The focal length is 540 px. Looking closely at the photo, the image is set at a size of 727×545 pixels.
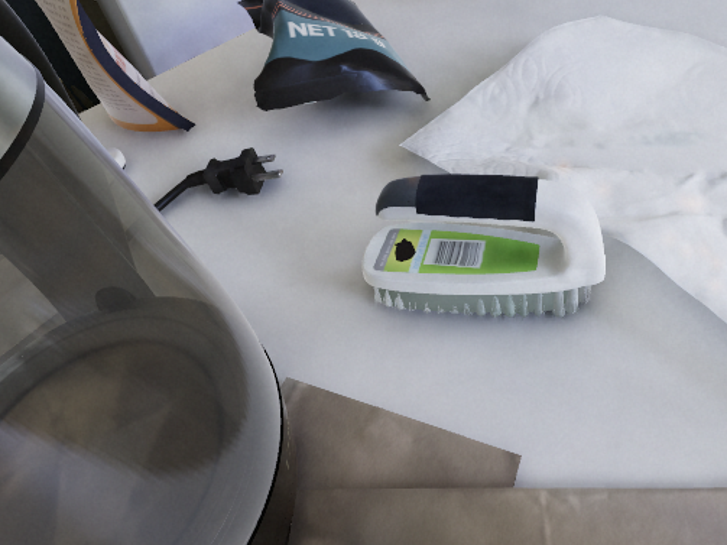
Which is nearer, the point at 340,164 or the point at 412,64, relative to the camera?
the point at 340,164

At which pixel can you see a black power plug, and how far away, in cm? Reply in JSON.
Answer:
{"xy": [249, 177], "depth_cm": 34.9}

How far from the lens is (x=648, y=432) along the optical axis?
0.696 ft

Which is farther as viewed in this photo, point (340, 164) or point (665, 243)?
point (340, 164)

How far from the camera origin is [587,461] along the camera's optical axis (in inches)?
8.21

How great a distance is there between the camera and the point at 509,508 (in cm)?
19.7

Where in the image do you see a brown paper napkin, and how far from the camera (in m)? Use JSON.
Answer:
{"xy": [327, 450], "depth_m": 0.228}

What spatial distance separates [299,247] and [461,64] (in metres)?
0.21

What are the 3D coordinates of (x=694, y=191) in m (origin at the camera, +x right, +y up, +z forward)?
(0.163, 0.040, 0.284)

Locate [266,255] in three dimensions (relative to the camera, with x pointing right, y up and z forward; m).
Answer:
(-0.058, 0.010, 0.320)

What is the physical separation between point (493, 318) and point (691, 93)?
0.19 metres

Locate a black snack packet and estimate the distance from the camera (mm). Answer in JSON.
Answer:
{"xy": [320, 15], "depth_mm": 399}

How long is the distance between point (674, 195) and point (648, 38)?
0.14 meters

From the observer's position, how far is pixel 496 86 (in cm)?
35.8

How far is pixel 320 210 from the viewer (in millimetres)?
338

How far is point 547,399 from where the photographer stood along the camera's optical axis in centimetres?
22.8

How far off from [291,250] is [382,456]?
140 millimetres

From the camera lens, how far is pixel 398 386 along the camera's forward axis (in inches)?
9.63

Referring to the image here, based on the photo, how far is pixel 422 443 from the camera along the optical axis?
0.22m

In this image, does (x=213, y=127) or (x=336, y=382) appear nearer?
(x=336, y=382)
